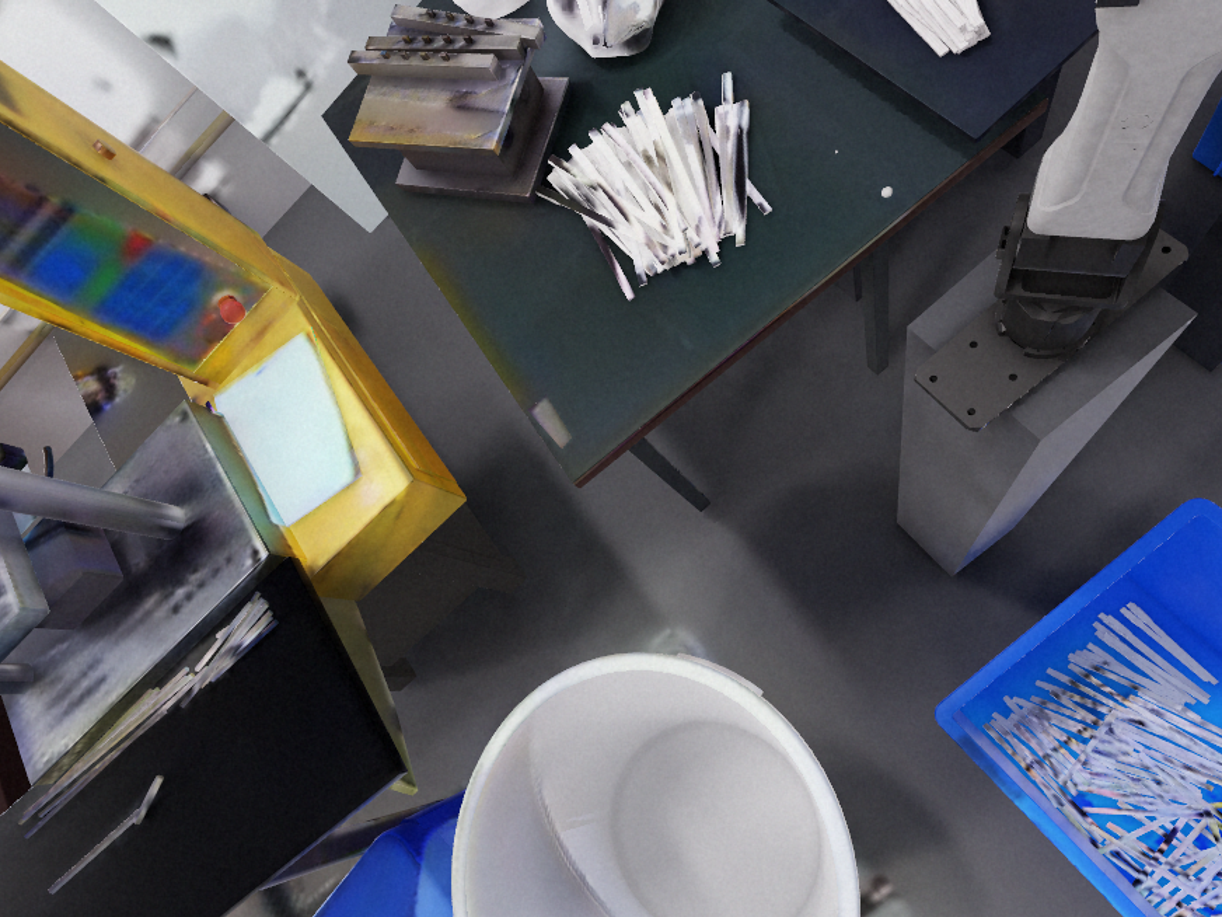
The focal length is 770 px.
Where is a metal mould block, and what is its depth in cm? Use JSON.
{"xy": [482, 122], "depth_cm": 81.6}
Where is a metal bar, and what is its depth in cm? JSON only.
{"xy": [482, 66], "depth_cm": 80.3}
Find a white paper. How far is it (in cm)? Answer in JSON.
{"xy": [300, 442], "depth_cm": 101.8}
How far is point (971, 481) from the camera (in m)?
0.843
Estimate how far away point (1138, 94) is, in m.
0.358
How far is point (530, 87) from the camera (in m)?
0.881
